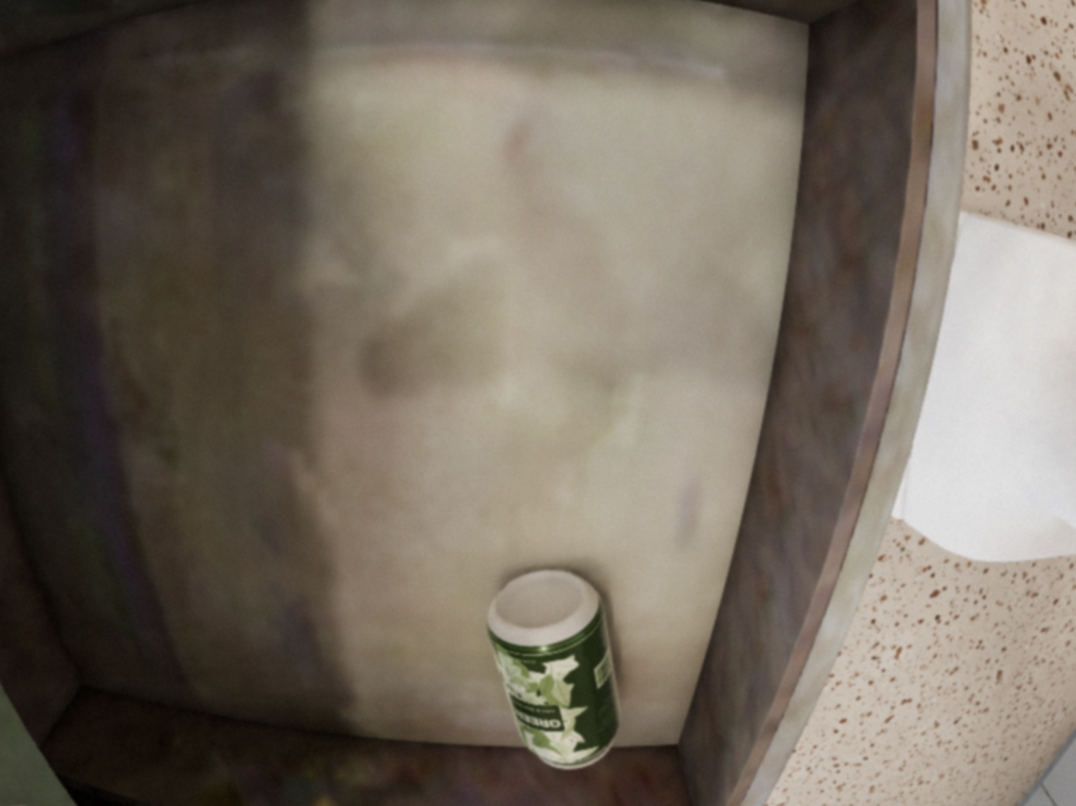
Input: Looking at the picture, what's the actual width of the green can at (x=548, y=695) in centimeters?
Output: 6.3
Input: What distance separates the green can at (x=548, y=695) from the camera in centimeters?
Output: 31.3
